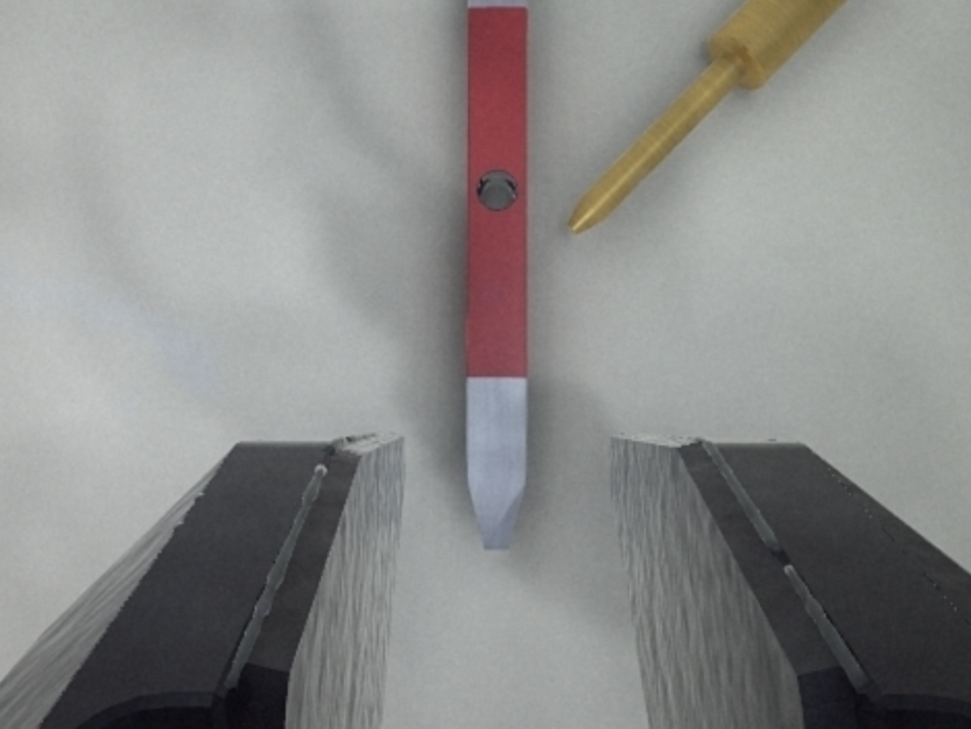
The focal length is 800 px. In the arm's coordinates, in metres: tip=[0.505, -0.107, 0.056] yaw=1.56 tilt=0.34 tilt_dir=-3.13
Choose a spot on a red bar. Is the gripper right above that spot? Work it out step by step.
Red bar: at (499, 154)
Going straight down, the gripper lands at: (504, 441)
Error right in the image ≈ 0.000 m
Error up in the image ≈ 0.038 m
Image right, in the arm's axes = (cos(yaw), sin(yaw)) = (cos(1.56), sin(1.56)) = (0.011, 1.000)
Image up, in the arm's axes = (-sin(yaw), cos(yaw)) = (-1.000, 0.011)
Move = error right · image right + error up · image up = 0.000 · (0.011, 1.000) + 0.038 · (-1.000, 0.011) = (-0.038, 0.000) m
New position = tip + move = (0.505, -0.107) + (-0.038, 0.000) = (0.467, -0.107) m
Distance to move = √((-0.038)² + 0.000²) = 0.038 m
Lined up (within 0.02 m)? 0.038 ≥ 0.02, so no
